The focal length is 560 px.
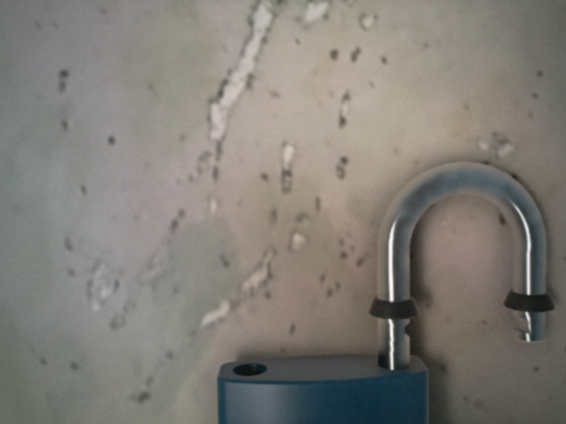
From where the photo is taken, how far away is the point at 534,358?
0.415ft

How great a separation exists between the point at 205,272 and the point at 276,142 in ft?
0.11

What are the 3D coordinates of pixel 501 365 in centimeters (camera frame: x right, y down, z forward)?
(5.1, 3.6, 12.7)

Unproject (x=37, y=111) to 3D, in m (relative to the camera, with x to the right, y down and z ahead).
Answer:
(-0.055, -0.023, 0.128)

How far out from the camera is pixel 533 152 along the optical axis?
12.3 centimetres

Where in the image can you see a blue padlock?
(368, 400)

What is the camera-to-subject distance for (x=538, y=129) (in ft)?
0.40

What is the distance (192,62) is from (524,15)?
0.07 meters

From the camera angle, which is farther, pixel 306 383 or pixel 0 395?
pixel 0 395

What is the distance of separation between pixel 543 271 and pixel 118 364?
0.10 metres

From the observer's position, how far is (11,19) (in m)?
0.13

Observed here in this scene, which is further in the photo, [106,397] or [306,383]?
[106,397]

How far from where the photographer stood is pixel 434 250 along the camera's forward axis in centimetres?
12.6

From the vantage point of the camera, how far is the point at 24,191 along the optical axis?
0.427 feet

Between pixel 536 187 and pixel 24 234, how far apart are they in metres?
0.12

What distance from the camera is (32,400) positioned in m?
0.13

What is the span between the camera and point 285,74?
0.408 feet
